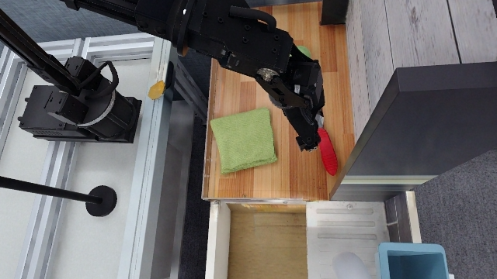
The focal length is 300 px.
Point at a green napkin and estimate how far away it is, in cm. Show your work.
Pixel: (255, 136)
Edges: (217, 146), (273, 134)
Apparent size = √((273 − 217)² + (146 − 134)²) = 57 px
True size ≈ 9.9 cm
Distance = focal length × true size ÷ apparent size = 300 × 9.9 ÷ 57 = 52.1 cm
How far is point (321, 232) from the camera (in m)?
0.451
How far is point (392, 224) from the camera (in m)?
0.416
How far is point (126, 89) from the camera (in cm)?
65.6
